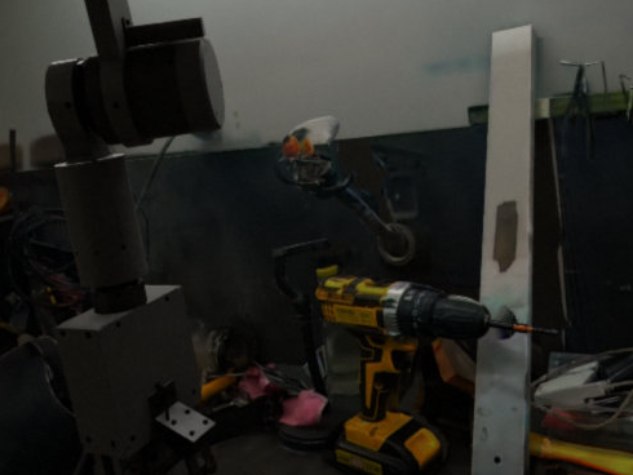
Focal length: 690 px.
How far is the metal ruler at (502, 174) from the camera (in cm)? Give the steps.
Physical span ≈ 4.7 cm
Opposite edges: (485, 174), (533, 175)
Span in pixels = √((533 - 485)² + (175 - 174)²) = 48 px
Distance from the camera = focal length · physical span / span in pixels = 690 · 4.7 / 48 = 67.6 cm
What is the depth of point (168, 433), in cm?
48.6
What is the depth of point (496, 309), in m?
0.690
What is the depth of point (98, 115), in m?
0.432
